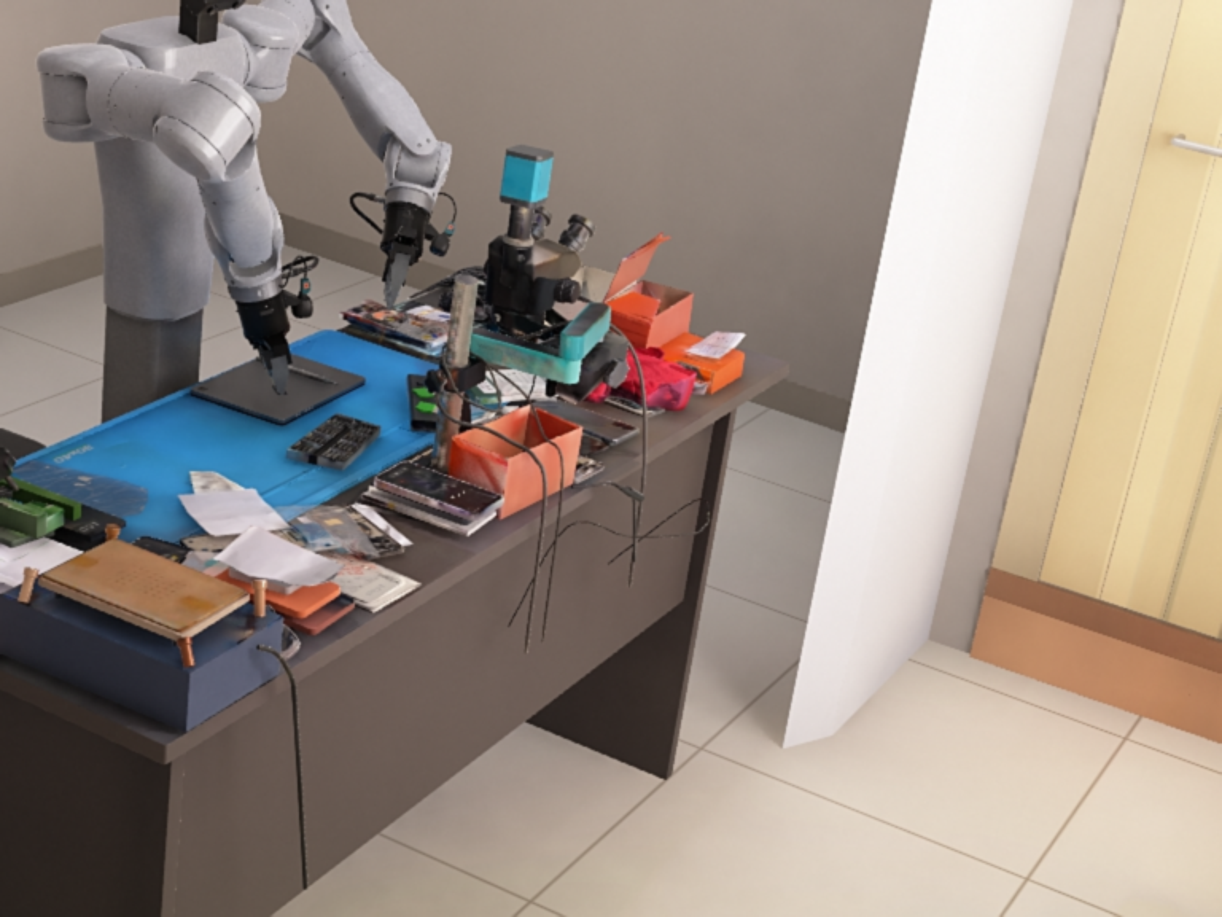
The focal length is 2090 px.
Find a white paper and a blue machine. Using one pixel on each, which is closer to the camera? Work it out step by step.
White paper: pixel (221, 518), depth ≈ 270.9 cm
Blue machine: pixel (145, 616), depth ≈ 225.5 cm
Comparison: 225.5 < 270.9
Closer to the camera: blue machine
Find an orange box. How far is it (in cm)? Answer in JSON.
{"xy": [653, 325], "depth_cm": 340.3}
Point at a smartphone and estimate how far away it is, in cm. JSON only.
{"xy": [419, 491], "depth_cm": 280.2}
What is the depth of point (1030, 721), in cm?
416.1
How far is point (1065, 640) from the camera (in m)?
4.272
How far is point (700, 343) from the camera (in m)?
3.481
